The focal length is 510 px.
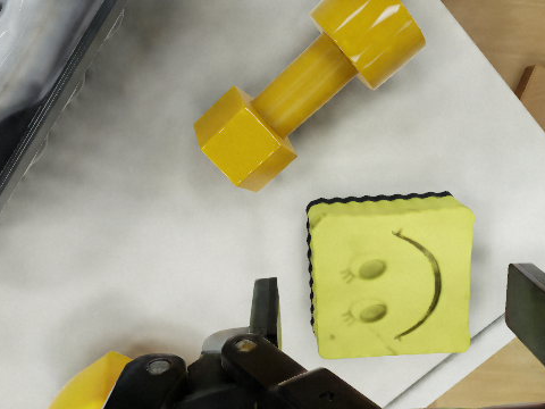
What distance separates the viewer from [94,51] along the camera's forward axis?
4.84 inches

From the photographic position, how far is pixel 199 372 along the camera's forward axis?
0.115 meters

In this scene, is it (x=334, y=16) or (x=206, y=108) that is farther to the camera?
(x=206, y=108)

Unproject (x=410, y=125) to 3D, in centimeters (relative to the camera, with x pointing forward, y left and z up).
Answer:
(16.7, -4.6, 2.6)

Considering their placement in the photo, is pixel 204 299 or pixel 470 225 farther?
pixel 204 299

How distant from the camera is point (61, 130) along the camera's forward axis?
168mm

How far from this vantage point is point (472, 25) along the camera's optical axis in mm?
265

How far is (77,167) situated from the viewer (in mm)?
171

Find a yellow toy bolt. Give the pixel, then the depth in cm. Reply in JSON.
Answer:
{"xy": [377, 43], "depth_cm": 13.1}

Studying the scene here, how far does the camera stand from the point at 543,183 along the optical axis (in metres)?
0.172

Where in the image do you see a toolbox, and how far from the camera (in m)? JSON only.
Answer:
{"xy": [47, 115], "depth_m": 0.121}

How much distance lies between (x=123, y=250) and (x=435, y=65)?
12.2 centimetres

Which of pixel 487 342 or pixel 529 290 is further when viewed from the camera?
pixel 487 342

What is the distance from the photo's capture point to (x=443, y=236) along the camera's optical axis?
15.6 centimetres

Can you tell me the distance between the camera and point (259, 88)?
0.545 ft

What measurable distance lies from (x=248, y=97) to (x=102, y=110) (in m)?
0.050

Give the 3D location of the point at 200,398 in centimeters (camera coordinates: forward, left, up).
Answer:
(10.7, 1.5, -4.1)

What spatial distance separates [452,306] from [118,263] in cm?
11.4

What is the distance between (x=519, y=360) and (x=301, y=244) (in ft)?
0.717
